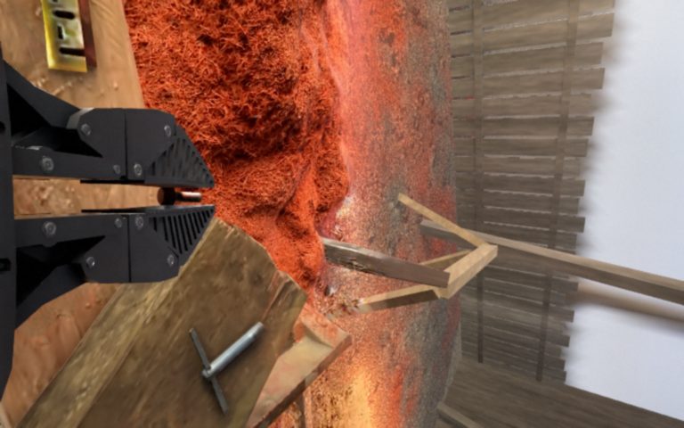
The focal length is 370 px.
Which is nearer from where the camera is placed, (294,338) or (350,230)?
(294,338)

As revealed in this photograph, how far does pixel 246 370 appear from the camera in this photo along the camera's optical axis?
396mm

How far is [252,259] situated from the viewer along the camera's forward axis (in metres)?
0.383

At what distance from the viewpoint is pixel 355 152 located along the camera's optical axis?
1.794 metres

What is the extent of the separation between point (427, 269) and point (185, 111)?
2.906ft

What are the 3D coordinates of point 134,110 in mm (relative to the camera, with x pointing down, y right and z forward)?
(-36, -72, 131)

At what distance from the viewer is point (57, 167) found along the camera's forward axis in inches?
3.78

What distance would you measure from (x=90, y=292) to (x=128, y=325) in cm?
5.5

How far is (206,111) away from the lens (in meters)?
0.869

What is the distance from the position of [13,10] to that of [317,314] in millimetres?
724

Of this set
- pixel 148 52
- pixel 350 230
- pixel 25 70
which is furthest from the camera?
pixel 350 230

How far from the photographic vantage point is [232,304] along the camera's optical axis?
369mm

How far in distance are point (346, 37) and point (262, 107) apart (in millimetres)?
811

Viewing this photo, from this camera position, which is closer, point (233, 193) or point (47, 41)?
point (47, 41)

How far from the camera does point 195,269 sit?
12.99 inches

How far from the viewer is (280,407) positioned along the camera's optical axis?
66.4 centimetres

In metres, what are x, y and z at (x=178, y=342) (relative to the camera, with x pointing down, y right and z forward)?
(0.112, -0.142, 0.326)
